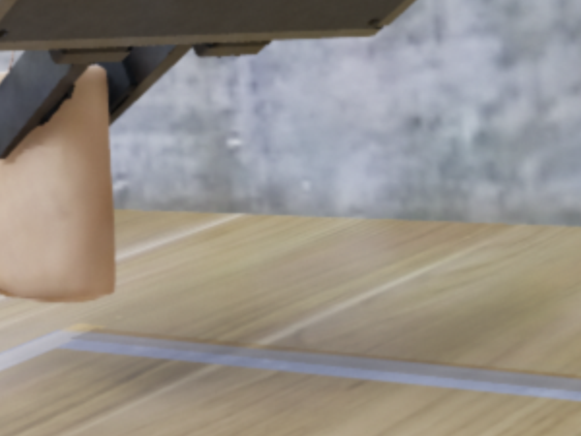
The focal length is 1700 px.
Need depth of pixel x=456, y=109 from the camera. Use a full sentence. The estimated depth of pixel x=456, y=109 from the camera is 83.5 cm.
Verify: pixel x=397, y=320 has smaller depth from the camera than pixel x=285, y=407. no
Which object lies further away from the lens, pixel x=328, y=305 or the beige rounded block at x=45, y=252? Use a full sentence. Between pixel x=328, y=305 and the beige rounded block at x=45, y=252, the one lying at greater depth is pixel x=328, y=305.
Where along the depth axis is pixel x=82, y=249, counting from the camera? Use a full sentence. The range from the camera to pixel x=82, y=249 is 58.1 cm.
